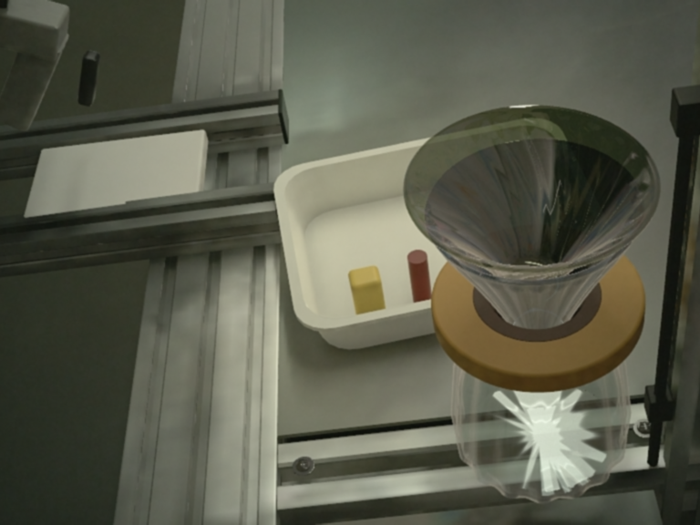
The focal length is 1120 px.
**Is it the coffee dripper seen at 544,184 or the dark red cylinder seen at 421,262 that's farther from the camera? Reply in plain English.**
Checking the coffee dripper seen at 544,184 against the dark red cylinder seen at 421,262, the farther from the camera turns out to be the dark red cylinder.

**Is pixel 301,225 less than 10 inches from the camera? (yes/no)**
no

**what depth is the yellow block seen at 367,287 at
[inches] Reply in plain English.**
The distance between the lens and the yellow block seen at 367,287 is 25.5 inches.

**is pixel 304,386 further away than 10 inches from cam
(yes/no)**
yes

